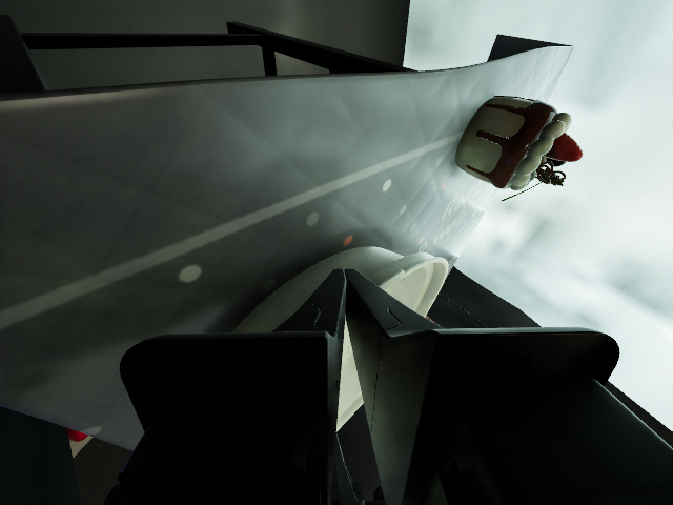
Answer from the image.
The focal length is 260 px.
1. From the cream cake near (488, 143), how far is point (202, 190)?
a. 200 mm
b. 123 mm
a
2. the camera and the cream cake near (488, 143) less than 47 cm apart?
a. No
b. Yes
b
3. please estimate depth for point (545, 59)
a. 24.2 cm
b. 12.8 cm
a
